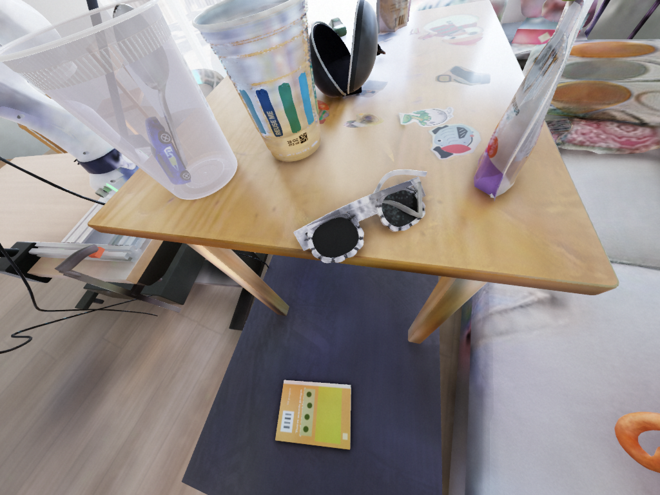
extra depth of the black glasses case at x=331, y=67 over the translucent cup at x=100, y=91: 0.209 meters.
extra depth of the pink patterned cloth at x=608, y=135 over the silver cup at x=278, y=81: 0.630 meters.
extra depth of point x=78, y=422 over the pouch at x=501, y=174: 0.855 meters.
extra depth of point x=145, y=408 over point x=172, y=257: 0.344 meters.
